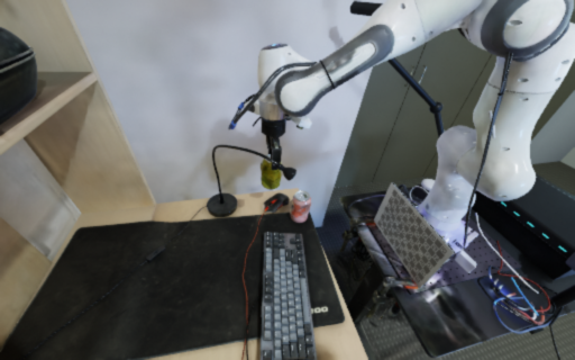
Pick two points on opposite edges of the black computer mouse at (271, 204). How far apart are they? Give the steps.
True size ≈ 10.9 cm
Edges: (263, 210), (287, 195)
Apparent size = √((287 - 263)² + (210 - 195)²) = 28 px
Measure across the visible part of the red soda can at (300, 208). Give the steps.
True size ≈ 11.9 cm
Edges: (297, 222), (304, 191)
Apparent size = √((304 - 297)² + (222 - 191)²) = 32 px
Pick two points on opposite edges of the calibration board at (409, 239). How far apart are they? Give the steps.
True size ≈ 26.9 cm
Edges: (380, 205), (437, 270)
Apparent size = √((437 - 380)² + (270 - 205)²) = 86 px
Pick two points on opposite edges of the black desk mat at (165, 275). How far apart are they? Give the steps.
True size ≈ 41.0 cm
Edges: (161, 221), (173, 354)
Apparent size = √((173 - 161)² + (354 - 221)²) = 134 px
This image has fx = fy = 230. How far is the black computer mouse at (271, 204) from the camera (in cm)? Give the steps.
Distance = focal length · true size / apparent size = 230 · 10.9 / 28 = 89.5 cm
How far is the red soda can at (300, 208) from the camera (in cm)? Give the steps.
Distance = focal length · true size / apparent size = 230 · 11.9 / 32 = 85.5 cm
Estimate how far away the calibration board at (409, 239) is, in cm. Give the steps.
Distance = focal length · true size / apparent size = 230 · 26.9 / 86 = 71.9 cm
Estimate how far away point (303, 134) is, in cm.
123.3
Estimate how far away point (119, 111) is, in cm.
94.7
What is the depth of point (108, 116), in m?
0.620
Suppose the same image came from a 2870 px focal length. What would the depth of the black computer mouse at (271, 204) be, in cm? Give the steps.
Distance = focal length · true size / apparent size = 2870 · 10.9 / 28 = 1117.2 cm
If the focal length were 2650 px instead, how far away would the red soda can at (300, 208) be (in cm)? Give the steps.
Distance = focal length · true size / apparent size = 2650 · 11.9 / 32 = 985.5 cm
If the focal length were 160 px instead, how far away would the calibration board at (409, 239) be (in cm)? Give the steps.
Distance = focal length · true size / apparent size = 160 · 26.9 / 86 = 50.0 cm
